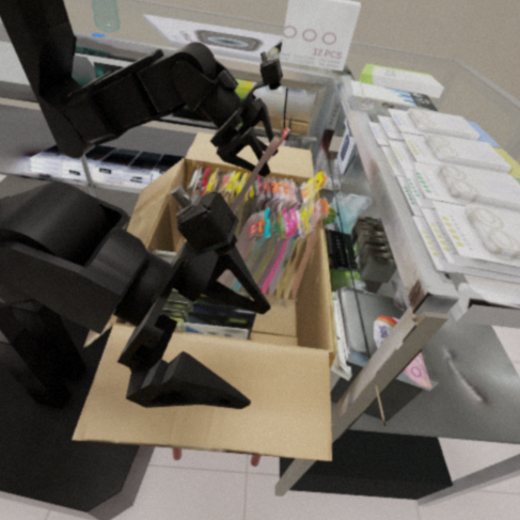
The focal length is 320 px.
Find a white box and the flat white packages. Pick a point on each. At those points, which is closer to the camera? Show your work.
White box: at (306, 40), depth ≈ 81.9 cm
Flat white packages: at (474, 229), depth ≈ 39.6 cm
Depths: 39.6 < 81.9
Closer to the camera: flat white packages
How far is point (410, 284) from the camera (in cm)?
39.1
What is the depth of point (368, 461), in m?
1.012
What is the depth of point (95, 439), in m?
0.363
